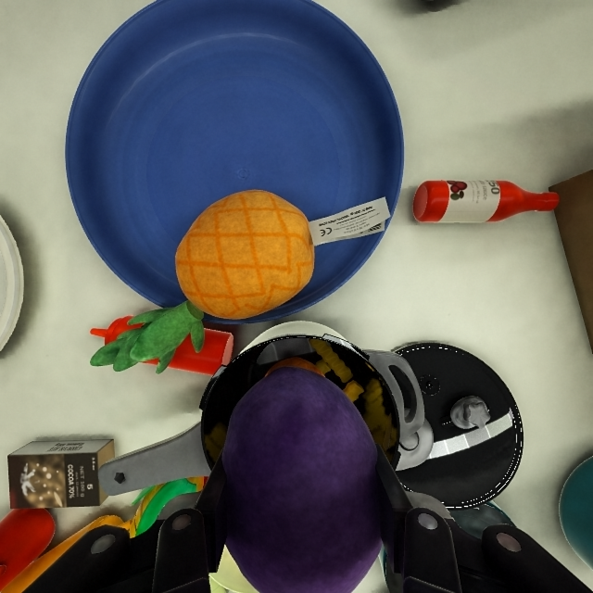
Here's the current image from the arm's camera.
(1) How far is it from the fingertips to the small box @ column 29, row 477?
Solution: 251 millimetres
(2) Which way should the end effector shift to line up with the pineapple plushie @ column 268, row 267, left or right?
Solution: Left
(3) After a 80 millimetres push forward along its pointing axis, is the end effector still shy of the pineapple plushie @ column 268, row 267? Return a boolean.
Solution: False
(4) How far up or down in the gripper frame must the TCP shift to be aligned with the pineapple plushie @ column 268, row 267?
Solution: Up 90 millimetres
